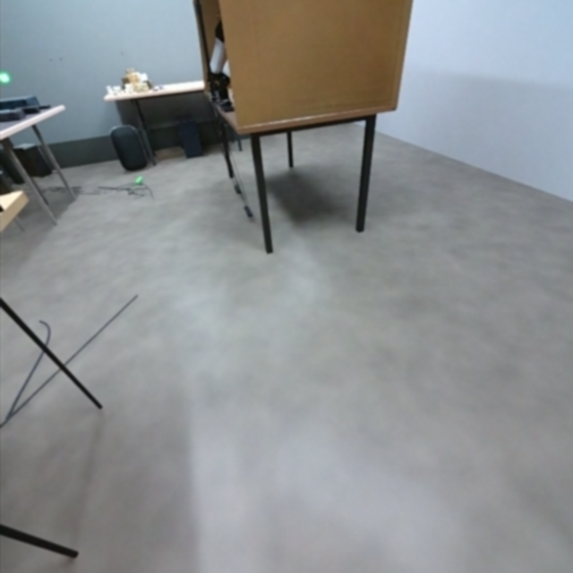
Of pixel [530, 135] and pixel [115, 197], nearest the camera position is pixel [530, 135].
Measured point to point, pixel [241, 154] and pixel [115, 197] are 159 cm apart.
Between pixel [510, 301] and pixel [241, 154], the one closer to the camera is pixel [510, 301].
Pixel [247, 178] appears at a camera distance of 302 cm.
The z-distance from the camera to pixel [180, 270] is 185 cm.
